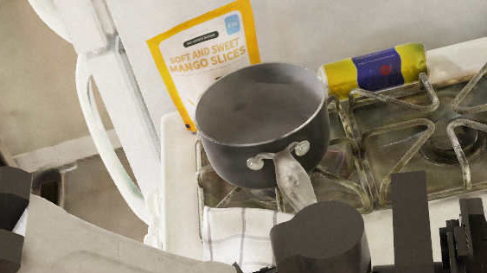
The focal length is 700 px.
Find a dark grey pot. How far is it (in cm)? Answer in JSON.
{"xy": [253, 123], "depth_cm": 95.9}
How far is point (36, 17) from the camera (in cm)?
221.5
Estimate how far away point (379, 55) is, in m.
0.970
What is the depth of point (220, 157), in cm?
84.0
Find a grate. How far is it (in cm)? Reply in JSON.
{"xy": [381, 200], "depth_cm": 83.9}
